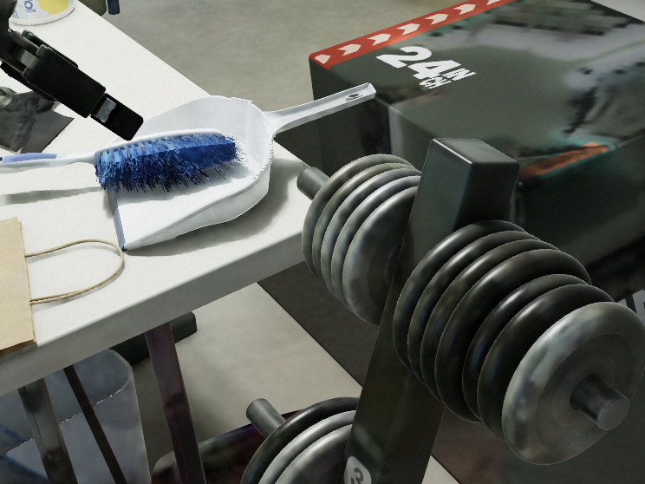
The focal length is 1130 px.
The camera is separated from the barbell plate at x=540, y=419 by 0.7 meters.
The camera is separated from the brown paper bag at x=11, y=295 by 1.2 meters.
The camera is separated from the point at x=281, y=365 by 2.4 meters.
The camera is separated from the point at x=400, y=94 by 2.3 meters.
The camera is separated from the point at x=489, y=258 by 0.8 meters.
